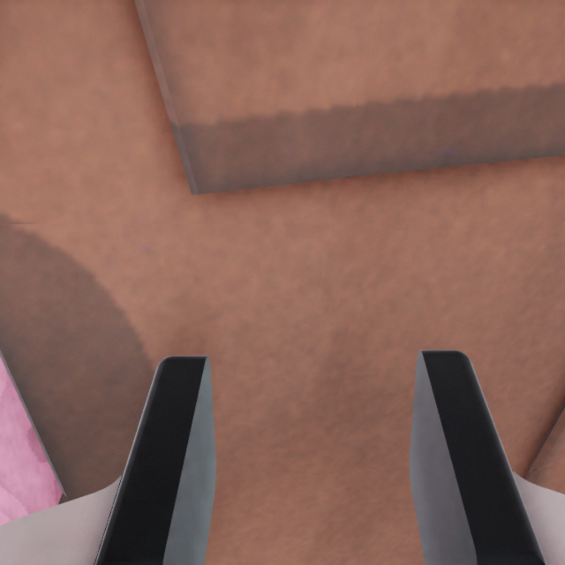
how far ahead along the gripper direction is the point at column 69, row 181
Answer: 3 centimeters
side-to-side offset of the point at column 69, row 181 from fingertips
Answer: Left by 4 centimeters
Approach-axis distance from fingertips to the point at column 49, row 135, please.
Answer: 3 centimeters
